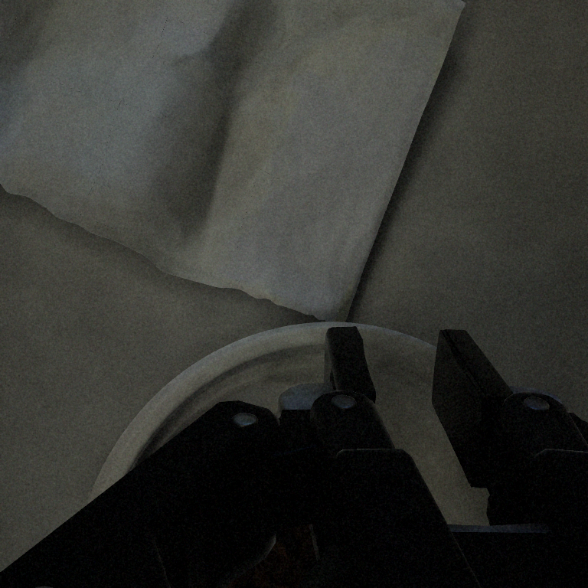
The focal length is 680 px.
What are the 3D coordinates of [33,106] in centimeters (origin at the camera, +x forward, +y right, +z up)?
(22.8, -8.7, 6.3)

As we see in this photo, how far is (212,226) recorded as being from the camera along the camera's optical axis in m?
0.231

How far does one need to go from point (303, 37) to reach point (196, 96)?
0.053 metres

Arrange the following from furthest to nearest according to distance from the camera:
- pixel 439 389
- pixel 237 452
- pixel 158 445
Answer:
pixel 158 445 → pixel 439 389 → pixel 237 452

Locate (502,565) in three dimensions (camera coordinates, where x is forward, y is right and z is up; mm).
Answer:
(91, 28, -36)

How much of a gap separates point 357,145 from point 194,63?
0.068m

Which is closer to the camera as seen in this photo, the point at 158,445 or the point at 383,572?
the point at 383,572

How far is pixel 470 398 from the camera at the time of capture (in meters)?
0.143

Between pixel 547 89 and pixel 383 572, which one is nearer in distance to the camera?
pixel 383 572

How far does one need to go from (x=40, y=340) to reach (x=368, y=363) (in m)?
0.117

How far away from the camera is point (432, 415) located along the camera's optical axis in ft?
0.766

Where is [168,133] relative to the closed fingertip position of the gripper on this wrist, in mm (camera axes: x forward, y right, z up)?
(52, -67, 71)

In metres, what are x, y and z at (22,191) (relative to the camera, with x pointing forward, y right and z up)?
(0.218, -0.087, 0.033)

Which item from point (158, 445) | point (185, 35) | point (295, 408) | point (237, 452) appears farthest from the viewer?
point (185, 35)

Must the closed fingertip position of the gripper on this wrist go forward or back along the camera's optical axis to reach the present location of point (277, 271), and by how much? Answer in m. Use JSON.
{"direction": "forward", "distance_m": 0.069}

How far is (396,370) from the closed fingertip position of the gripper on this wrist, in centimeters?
5.6

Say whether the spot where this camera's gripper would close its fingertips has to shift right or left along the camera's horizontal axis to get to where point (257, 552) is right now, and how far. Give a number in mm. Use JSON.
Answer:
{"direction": "left", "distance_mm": 32}

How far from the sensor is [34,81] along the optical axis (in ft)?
0.762

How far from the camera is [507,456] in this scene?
12.8 cm

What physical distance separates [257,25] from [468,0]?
11.3 centimetres

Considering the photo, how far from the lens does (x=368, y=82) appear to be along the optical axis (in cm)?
26.0

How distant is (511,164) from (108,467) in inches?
8.44

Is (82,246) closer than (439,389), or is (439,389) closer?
(439,389)

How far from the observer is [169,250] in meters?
0.225

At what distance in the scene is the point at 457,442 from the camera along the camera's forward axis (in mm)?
151

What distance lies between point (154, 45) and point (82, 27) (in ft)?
0.082

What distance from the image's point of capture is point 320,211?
0.253 m
